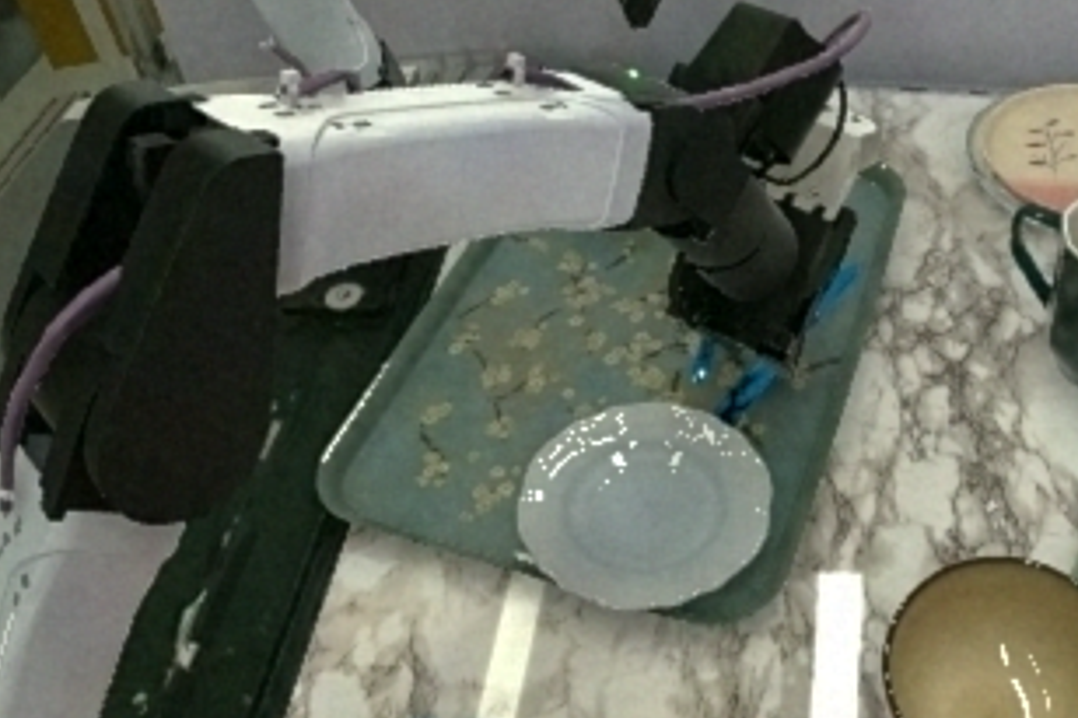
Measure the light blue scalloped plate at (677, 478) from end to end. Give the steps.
Real size ≈ 14.7 cm
Endpoints: (518, 506), (769, 506)
Apparent size = 769 - 518 = 251 px
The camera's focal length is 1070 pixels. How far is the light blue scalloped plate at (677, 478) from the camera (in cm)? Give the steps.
Distance from the camera = focal length · real size / apparent size = 1070 · 14.7 / 251 = 62.7 cm
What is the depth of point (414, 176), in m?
0.355
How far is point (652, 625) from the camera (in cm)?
59.3
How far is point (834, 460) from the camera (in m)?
0.634
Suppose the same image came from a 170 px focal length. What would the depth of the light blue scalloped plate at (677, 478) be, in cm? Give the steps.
Distance from the camera = focal length · real size / apparent size = 170 · 14.7 / 251 = 10.0 cm
